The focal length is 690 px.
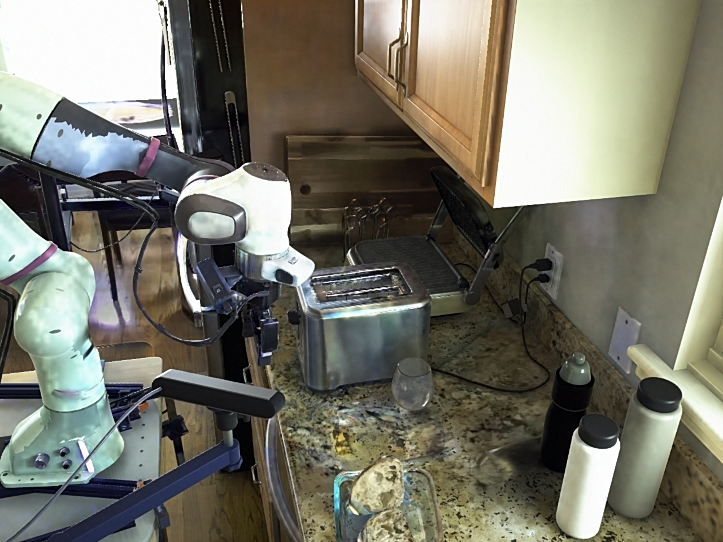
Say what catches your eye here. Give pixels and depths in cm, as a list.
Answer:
- white water bottle (573, 515): 110.2 cm
- grey flask (637, 451): 109.7 cm
- silver toaster (339, 306): 136.0 cm

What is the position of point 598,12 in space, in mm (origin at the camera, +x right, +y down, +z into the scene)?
(342, -374, 1002)

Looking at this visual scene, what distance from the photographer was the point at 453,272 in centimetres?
171.6

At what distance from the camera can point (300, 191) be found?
1.977 meters

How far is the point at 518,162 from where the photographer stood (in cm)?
108.8

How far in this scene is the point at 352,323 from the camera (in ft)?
4.477

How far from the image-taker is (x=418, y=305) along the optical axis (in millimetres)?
1382

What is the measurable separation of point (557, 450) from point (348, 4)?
4.021 feet

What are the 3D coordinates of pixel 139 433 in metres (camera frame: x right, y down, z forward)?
(-0.460, 0.336, 1.439)

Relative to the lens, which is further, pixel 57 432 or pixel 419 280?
pixel 419 280

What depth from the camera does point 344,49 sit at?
1.859m

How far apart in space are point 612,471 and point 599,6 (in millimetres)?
691

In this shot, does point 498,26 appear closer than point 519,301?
Yes

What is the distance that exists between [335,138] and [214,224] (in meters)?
0.917

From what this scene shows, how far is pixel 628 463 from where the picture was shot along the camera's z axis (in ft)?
3.662

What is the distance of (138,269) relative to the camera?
1.137 m

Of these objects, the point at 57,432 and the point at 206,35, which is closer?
the point at 57,432

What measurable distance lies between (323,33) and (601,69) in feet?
3.151
